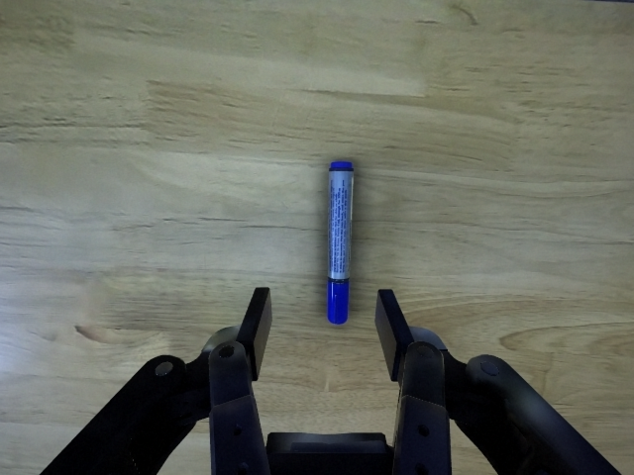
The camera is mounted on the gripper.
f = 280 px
What distance separates the blue marker pen at (x=336, y=183) from the camera?
Answer:
approximately 8.0 inches
please estimate depth for the surface at (x=586, y=162)
Answer:
approximately 8.6 inches
Which sits in front relative to the camera, the surface at (x=343, y=198) or the surface at (x=80, y=319)?
Answer:
the surface at (x=343, y=198)
i need the depth for the surface at (x=22, y=251)
Answer:
approximately 9.2 inches
